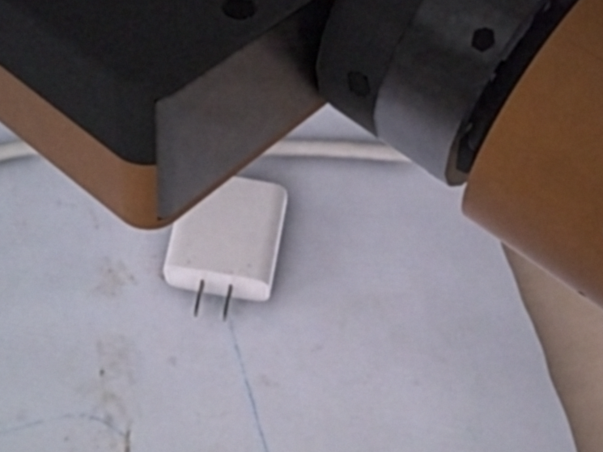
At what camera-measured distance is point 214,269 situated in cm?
39.1

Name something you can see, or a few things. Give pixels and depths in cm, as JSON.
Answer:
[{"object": "white usb wall charger", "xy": [239, 245], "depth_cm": 39.6}]

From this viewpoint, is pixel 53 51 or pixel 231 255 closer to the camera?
pixel 53 51

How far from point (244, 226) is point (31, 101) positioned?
0.252 meters

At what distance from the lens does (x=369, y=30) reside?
15.0 cm

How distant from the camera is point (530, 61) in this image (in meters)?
0.142

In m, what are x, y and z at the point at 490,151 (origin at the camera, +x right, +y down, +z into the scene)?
(0.029, -0.011, 0.141)

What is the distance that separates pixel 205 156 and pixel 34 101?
0.096ft

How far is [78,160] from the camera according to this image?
0.150 meters

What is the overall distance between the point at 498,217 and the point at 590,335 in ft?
1.016

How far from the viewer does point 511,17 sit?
14.0 centimetres

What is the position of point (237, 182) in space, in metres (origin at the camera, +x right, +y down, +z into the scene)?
(-0.029, -0.020, 0.408)

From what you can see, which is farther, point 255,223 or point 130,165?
point 255,223

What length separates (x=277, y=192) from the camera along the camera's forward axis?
0.408m

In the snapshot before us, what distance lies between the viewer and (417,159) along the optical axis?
161 millimetres

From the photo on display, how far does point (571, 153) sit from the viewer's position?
0.134 metres
